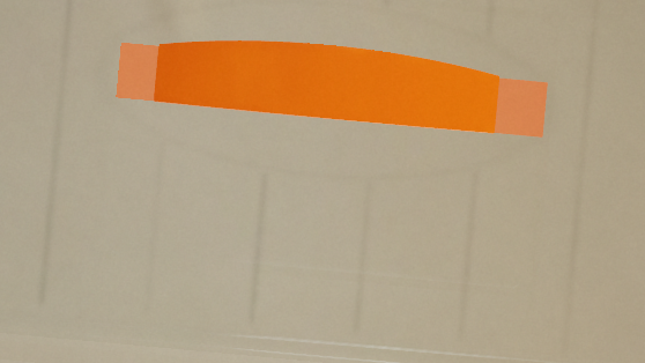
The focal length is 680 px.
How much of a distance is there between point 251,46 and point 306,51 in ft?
0.067

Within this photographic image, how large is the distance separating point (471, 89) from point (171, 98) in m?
0.111

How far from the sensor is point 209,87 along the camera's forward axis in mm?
251

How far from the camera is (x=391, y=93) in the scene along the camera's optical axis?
0.245 metres

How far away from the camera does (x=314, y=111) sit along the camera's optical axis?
24.3 cm

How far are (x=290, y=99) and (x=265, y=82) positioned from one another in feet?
0.037

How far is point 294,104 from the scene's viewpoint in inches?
9.60

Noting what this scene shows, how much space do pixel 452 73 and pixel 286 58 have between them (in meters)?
0.061

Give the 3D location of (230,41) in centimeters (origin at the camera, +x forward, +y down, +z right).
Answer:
(25.0, -5.1, -3.3)

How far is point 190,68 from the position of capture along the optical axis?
0.254 meters

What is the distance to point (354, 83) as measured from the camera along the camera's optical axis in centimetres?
24.4

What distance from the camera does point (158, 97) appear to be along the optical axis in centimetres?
25.9

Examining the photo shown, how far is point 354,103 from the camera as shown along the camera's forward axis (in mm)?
243

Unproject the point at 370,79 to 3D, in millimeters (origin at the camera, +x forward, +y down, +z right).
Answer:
(244, -36, 17)

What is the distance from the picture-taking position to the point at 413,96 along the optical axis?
0.246 m

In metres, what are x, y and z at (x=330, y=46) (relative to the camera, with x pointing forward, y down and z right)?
(0.244, -0.048, 0.003)

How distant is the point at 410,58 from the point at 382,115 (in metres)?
0.023
